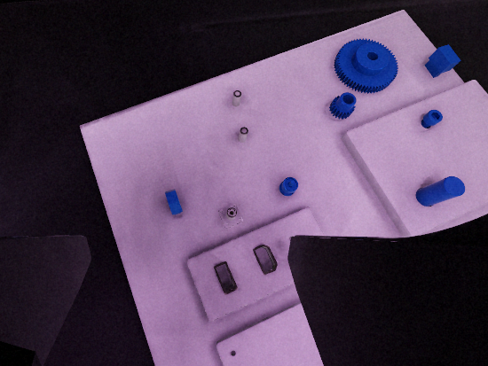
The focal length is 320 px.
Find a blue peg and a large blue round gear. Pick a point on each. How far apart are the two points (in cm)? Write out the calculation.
Blue peg: pixel (430, 194), depth ≈ 26.4 cm
Large blue round gear: pixel (377, 72), depth ≈ 32.4 cm
Gap in the image plane ≈ 11.7 cm
Depth gap = 32.4 − 26.4 = 6.0 cm
Total distance = √(gap in the image plane² + depth gap²) = √(11.7² + 6.0²) = 13.1 cm
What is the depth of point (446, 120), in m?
0.31
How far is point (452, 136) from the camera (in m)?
0.30
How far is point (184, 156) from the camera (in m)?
0.31
